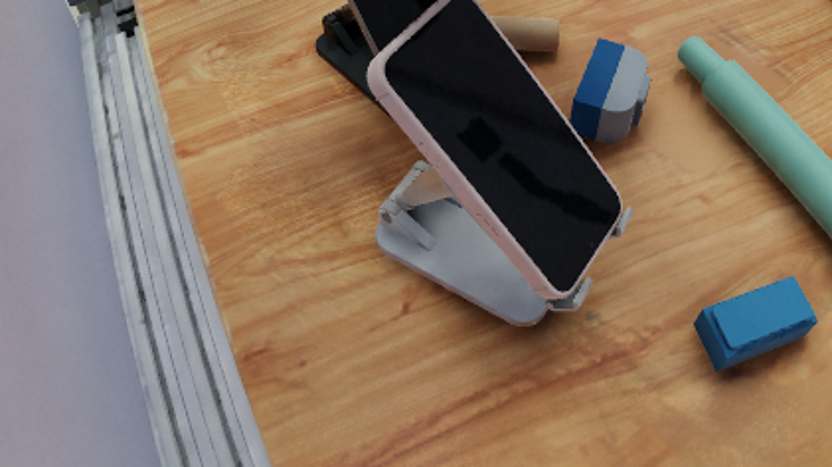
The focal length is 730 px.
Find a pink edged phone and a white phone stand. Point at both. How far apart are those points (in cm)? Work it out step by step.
Pink edged phone: at (508, 125), depth: about 34.1 cm
White phone stand: at (421, 208), depth: about 43.9 cm
Offset in the image plane: about 5.7 cm
Depth offset = 43.9 - 34.1 = 9.8 cm
Straight-line distance = sqrt(offset in the image plane^2 + depth offset^2) = sqrt(5.7^2 + 9.8^2) = 11.3 cm
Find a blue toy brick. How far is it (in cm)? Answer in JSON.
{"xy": [781, 305], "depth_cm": 36.5}
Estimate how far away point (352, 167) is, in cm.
47.0
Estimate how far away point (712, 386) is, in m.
0.37
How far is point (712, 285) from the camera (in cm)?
40.2
